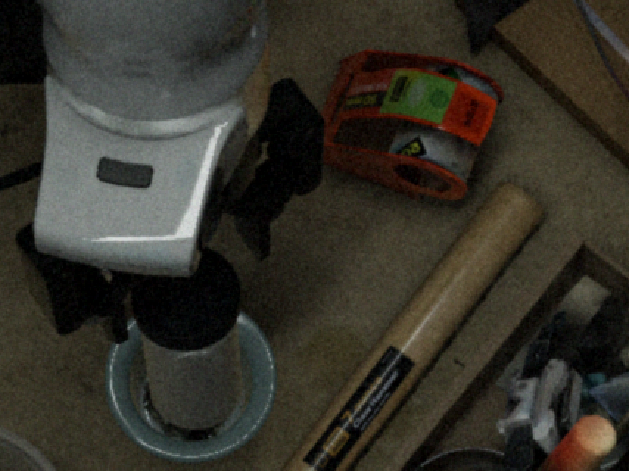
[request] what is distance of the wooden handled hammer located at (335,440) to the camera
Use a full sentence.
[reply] From where the picture was taken, the wooden handled hammer located at (335,440) is about 1.28 m away.
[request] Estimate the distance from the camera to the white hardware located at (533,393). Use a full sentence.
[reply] From the viewpoint of this photo, the white hardware located at (533,393) is 1.27 m away.
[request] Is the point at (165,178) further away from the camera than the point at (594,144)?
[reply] No.
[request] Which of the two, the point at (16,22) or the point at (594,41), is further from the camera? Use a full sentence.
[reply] Comparing how far the point at (16,22) and the point at (594,41) are from the camera, the farther is the point at (594,41).
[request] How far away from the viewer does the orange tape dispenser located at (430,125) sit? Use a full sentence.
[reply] As far as I can tell, the orange tape dispenser located at (430,125) is 1.27 m from the camera.
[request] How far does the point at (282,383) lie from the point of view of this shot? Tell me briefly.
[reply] The camera depth at the point at (282,383) is 1.30 m.
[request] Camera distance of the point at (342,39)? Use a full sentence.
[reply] The point at (342,39) lies at roughly 1.36 m from the camera.
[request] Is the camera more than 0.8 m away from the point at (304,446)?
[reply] Yes.
